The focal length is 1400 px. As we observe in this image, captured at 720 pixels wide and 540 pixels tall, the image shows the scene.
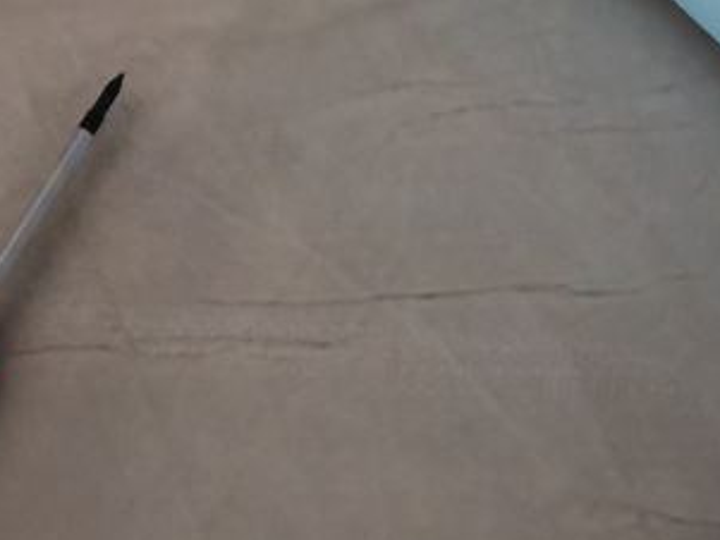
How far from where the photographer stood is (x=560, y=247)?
20.9cm

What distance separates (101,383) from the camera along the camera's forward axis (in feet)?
0.673

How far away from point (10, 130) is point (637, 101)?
100 mm

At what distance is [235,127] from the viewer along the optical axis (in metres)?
0.221

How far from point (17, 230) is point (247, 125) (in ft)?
0.131

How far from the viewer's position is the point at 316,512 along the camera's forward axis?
195 millimetres

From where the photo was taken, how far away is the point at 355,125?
22.0 centimetres

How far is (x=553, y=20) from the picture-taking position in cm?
22.5

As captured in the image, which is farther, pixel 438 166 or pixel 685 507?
pixel 438 166

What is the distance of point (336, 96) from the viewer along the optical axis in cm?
22.2

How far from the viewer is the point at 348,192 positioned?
21.5cm

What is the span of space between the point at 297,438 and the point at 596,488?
4.2 centimetres

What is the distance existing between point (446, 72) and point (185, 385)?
0.065 metres

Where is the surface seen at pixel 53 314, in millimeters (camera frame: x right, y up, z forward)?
(-46, -7, 210)

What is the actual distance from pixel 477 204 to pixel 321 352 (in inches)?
1.30

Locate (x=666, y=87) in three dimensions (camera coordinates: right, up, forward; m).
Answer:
(0.047, 0.028, 0.219)

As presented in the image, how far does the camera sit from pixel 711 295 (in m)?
0.204

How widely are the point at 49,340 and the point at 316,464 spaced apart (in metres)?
0.045

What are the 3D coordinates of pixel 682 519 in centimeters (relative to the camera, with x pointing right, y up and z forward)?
(4.3, -3.4, 19.2)
